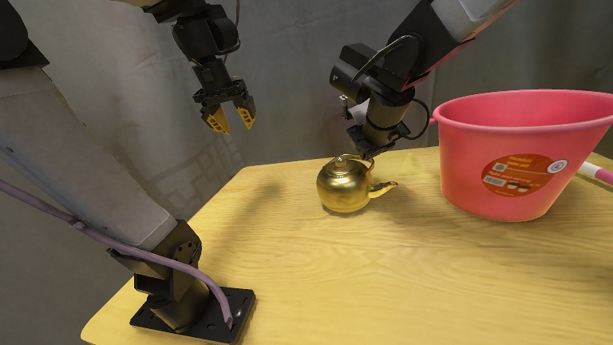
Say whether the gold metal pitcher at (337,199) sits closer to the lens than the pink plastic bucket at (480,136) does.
no

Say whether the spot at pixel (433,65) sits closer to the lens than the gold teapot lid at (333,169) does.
yes

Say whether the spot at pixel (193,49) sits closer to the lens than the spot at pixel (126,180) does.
no

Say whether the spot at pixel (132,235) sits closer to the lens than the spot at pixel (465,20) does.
no

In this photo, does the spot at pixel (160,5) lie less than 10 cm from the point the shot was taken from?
no

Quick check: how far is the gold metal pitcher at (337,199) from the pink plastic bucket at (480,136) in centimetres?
I get 25.0 cm.

